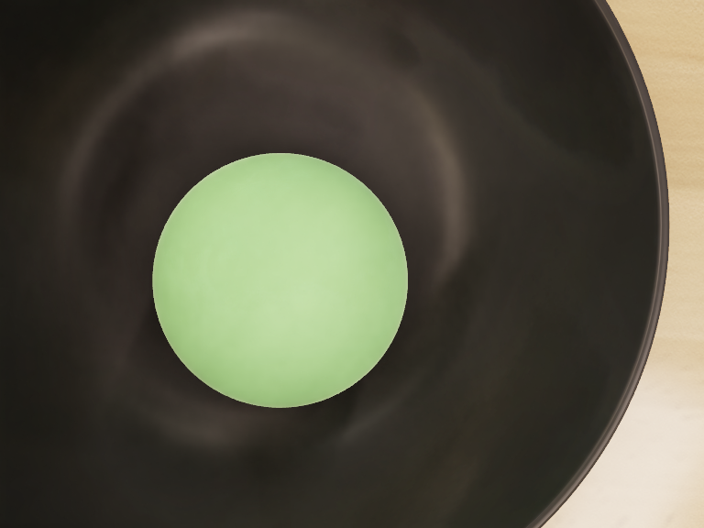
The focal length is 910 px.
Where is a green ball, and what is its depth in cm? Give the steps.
Pixel: (291, 330)
Opposite edges: (153, 280), (407, 280)
Apparent span = 407 - 153 = 254 px
True span: about 5.7 cm
Depth = focal length * true span / apparent span = 910 * 5.7 / 254 = 20.4 cm
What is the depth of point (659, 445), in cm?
26.0
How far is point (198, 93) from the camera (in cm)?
24.1
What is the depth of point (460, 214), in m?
0.24
